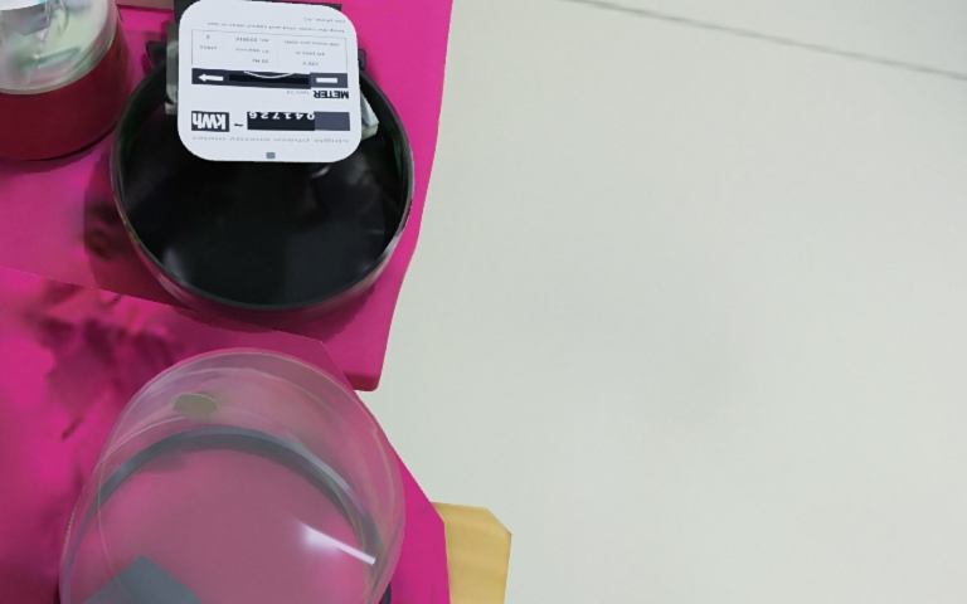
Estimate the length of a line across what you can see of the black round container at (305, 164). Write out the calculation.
Real size ≈ 17.3 cm
Edges: (109, 164), (414, 164)
Size in the image = 414 - 109 = 305 px
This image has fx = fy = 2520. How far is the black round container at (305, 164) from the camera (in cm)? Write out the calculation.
Distance = focal length * real size / size in the image = 2520 * 17.3 / 305 = 142.9 cm
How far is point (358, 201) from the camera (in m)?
1.470
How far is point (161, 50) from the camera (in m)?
1.495
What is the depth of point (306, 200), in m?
1.466
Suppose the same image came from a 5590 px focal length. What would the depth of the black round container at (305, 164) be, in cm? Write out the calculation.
Distance = focal length * real size / size in the image = 5590 * 17.3 / 305 = 317.1 cm
